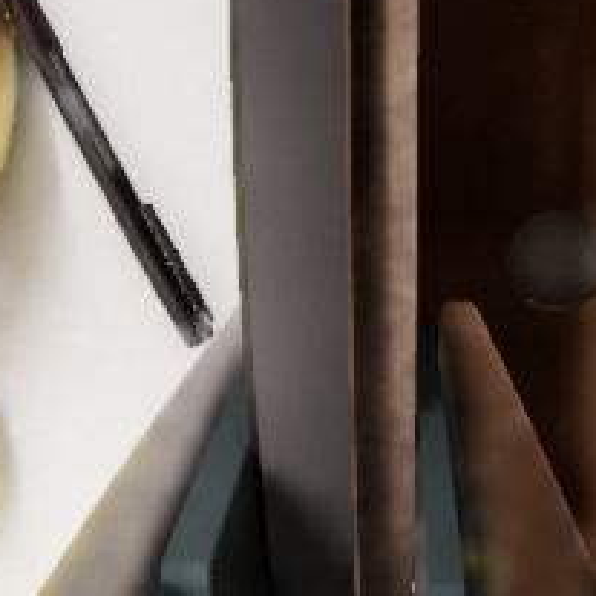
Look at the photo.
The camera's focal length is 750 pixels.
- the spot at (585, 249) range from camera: 18 cm.
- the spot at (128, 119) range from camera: 19 cm.
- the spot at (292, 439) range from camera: 5 cm.
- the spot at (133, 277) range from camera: 20 cm.
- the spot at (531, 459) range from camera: 5 cm.
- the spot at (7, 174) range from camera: 20 cm.
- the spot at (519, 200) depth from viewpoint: 18 cm.
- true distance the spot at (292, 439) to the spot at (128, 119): 16 cm.
